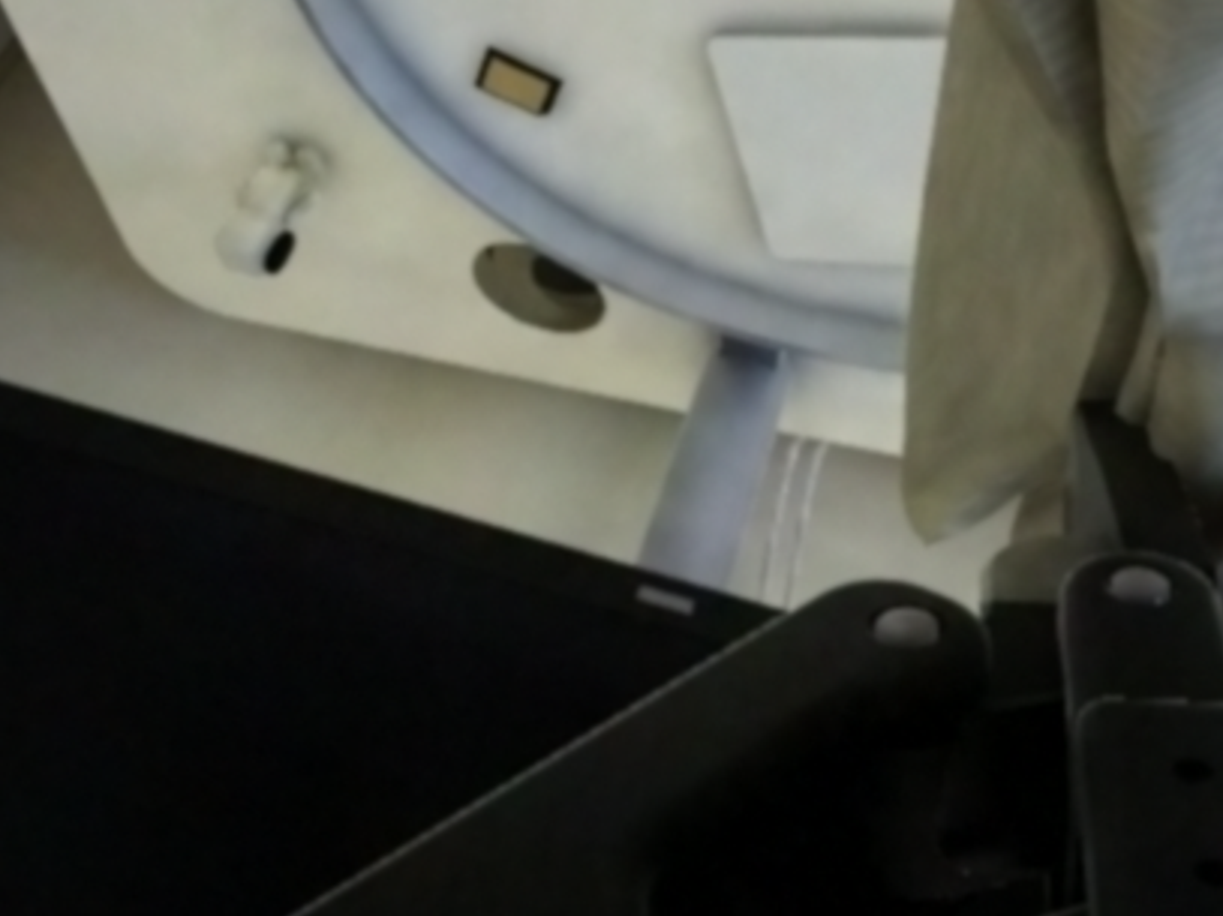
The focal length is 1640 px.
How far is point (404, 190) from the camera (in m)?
0.729
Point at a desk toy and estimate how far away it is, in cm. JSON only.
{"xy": [253, 247], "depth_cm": 68.4}
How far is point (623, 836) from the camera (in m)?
0.096
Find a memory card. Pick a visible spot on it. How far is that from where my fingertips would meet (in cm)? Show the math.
Where the fingertips would meet: at (1176, 485), depth ≈ 17.0 cm
Memory card: at (500, 79), depth ≈ 65.0 cm
Forward = object depth - fingertip depth = 65.0 - 17.0 = 48.0 cm
Right of the fingertips ≈ -17.2 cm
Down from the fingertips ≈ -13.6 cm
Distance = sqrt(forward^2 + right^2 + down^2) = sqrt(48.0^2 + (-17.2)^2 + (-13.6)^2) = 52.8 cm
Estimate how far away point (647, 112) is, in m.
0.652
